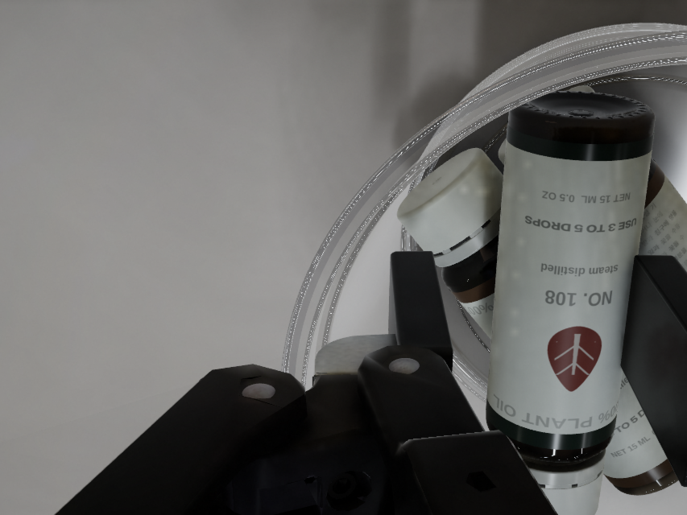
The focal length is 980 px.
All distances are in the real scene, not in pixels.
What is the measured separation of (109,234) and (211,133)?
36mm

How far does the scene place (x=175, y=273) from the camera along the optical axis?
0.229 m

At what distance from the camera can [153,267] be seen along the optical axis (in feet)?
0.754

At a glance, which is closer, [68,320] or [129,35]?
[129,35]

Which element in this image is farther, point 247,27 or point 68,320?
point 68,320

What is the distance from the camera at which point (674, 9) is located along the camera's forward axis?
189 millimetres

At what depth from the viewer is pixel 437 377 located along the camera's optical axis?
4.75 inches

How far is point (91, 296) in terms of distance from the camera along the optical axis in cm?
23.6

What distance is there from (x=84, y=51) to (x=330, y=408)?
12.2 centimetres

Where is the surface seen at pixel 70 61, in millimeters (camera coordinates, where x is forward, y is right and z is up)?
(213, -60, 43)

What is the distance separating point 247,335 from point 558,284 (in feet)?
0.306

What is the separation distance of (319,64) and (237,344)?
0.233 ft

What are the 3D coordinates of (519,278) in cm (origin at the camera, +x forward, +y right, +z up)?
(16.5, 3.0, -0.3)

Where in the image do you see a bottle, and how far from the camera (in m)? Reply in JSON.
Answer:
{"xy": [572, 254], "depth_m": 0.159}

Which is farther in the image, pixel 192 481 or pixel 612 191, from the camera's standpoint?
pixel 612 191

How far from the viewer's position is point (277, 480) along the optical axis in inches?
4.59

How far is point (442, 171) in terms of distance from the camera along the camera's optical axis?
198mm

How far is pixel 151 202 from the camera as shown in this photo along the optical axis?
22.3cm
